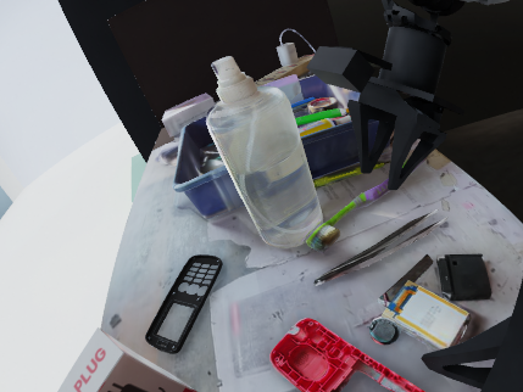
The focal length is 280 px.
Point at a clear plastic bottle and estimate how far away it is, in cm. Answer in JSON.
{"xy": [263, 135], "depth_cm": 20.2}
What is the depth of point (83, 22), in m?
0.88
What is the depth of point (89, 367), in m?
0.13
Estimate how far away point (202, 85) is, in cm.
64.1
